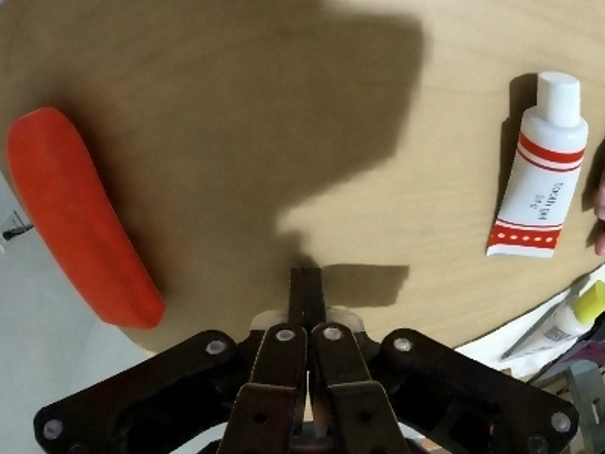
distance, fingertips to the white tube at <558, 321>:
19 centimeters.
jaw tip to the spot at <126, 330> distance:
14 centimeters.
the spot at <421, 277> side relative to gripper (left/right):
Right.
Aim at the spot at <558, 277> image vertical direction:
Down.
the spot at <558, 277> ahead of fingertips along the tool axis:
1 centimeter.
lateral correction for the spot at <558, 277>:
Right.
